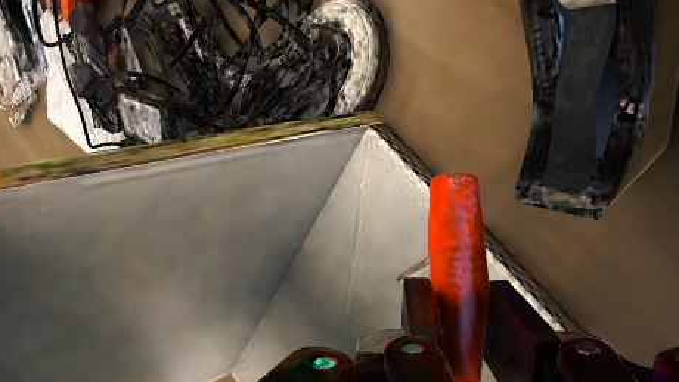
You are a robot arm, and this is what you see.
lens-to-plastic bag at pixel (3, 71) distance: 82 cm
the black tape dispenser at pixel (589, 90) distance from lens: 25 cm
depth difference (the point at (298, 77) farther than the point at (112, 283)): 10 cm
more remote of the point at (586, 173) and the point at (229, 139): The point at (229, 139)
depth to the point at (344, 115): 38 cm
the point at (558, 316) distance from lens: 32 cm
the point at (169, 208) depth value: 32 cm
